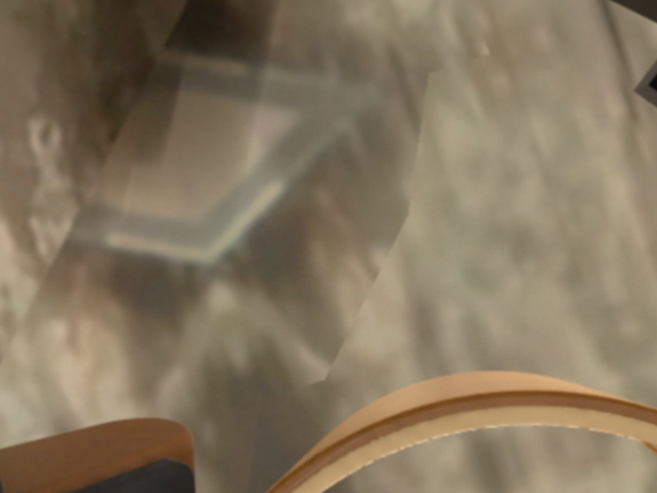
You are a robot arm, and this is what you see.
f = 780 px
estimated 3D distance, point 584,422 to point 394,424: 19 mm.
point 394,424 distance to camera: 80 mm.
point 648,437 depth estimate: 77 mm.
camera depth of point 58,488: 84 mm.
deeper of point 115,429 and point 584,422: Point 115,429.
